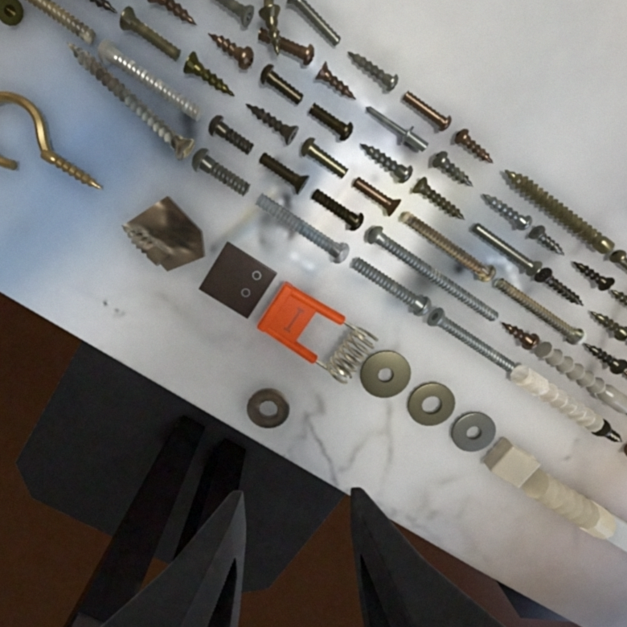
What's the depth to the brass bolt at 484,271, in inches? Roughly is fine. Digits only.
5
The washer at 272,395 — depth, in inches? Roughly is fine. Digits only.
6
Depth of the point at 405,137 from the viewer, in inches? Roughly is fine. Digits only.
5
Which is the far one, the point at 620,260 or the screw at 118,59?
point at 620,260
What's the depth to the point at 157,400, in inches? Roughly is fine. Digits only.
27
